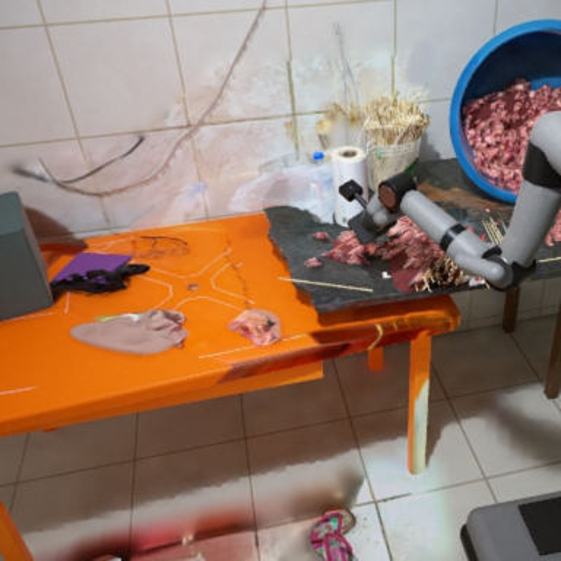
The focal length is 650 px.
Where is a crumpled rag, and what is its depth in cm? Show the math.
Position in the image: (149, 327)
Edges: (87, 343), (180, 326)
Apparent size = sqrt((180 - 87)**2 + (343 - 326)**2) = 95 px
Actual size ~ 22.5 cm
Distance from the camera = focal length * actual size / apparent size = 650 * 22.5 / 95 = 153.9 cm
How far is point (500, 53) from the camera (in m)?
1.946
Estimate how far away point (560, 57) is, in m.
1.941
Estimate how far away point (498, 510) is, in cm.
174.6
